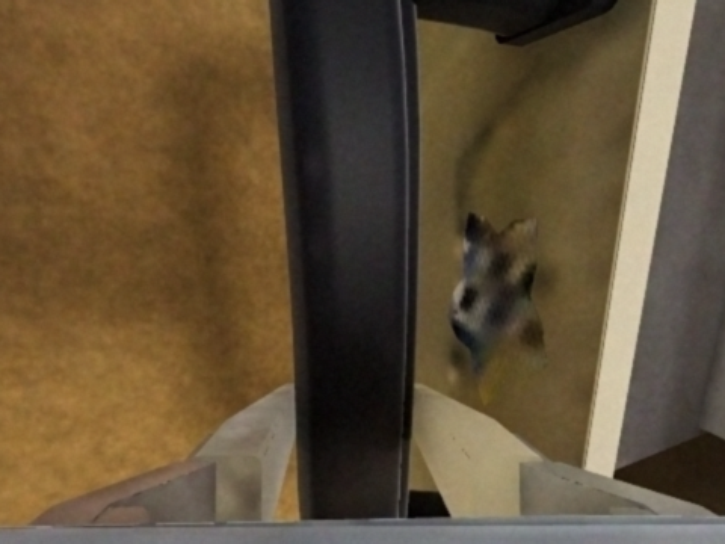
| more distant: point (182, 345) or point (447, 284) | Point (182, 345) |
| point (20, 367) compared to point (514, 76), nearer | Point (514, 76) |
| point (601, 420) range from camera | 4.9 in |
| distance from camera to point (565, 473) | 2.6 in |
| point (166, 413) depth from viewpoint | 9.4 in |
